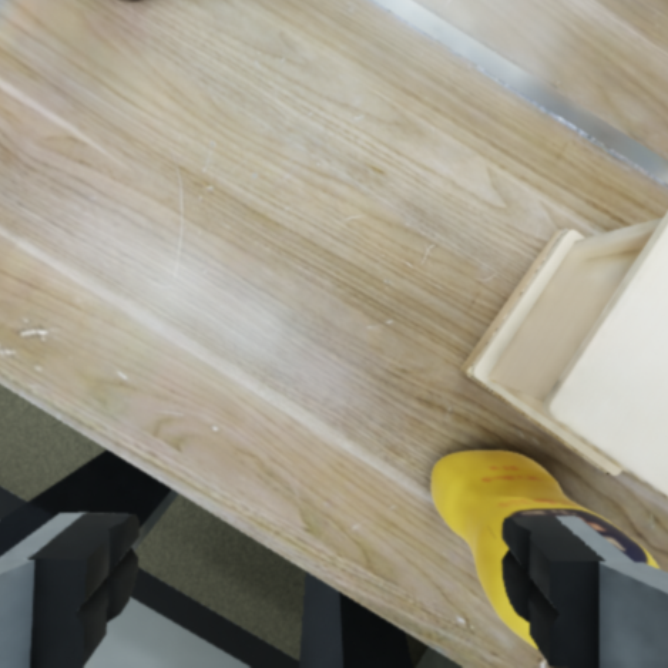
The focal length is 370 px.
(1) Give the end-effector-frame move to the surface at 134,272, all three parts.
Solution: 0.166 m left / 0.086 m up / 0.244 m forward
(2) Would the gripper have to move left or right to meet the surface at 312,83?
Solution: left
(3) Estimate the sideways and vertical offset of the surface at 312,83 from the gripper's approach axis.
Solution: 0.012 m left / 0.253 m up
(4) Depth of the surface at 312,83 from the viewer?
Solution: 0.328 m
